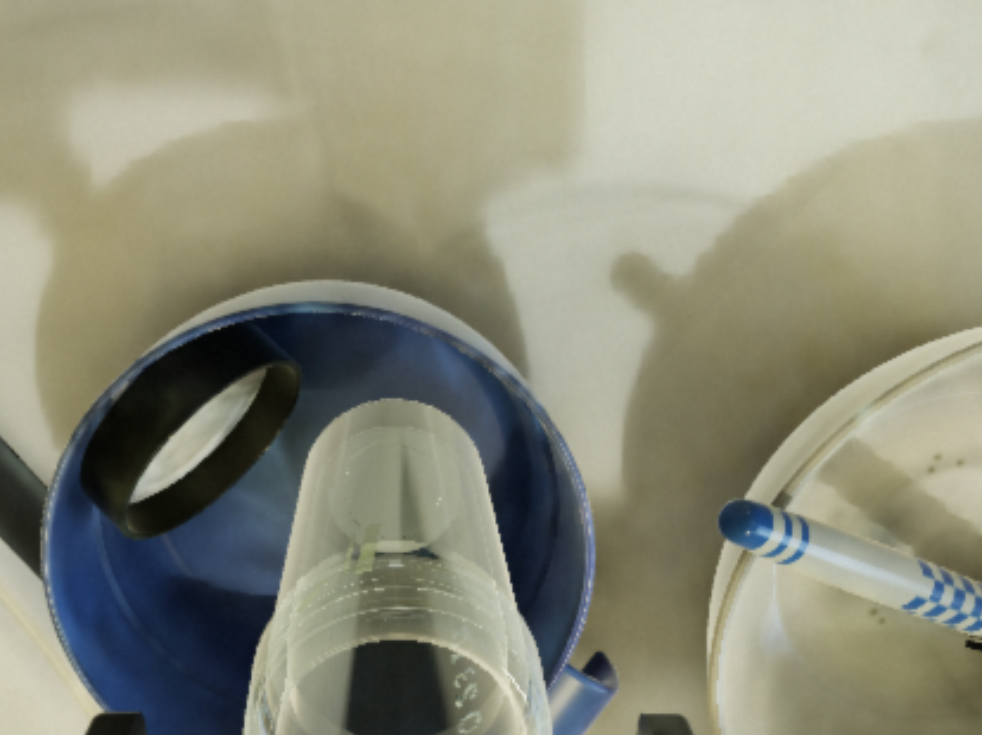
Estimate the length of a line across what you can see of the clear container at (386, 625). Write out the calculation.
True size ≈ 3.9 cm
Opposite edges: (265, 625), (528, 625)
Apparent size = 528 − 265 = 263 px
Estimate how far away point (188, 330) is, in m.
0.189
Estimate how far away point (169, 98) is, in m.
0.225
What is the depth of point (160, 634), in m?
0.242
